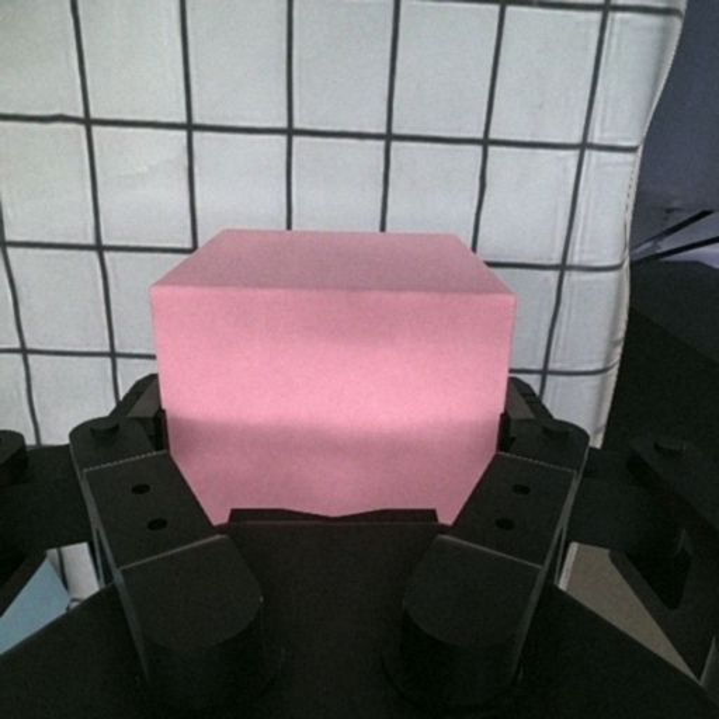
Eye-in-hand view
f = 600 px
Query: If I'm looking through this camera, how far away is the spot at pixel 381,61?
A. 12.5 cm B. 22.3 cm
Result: B
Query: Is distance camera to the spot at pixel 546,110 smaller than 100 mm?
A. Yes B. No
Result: B
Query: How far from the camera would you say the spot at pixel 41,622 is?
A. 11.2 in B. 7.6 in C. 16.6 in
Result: A
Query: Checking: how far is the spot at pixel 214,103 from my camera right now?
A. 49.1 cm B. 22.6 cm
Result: B
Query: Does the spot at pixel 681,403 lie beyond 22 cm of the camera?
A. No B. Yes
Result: B
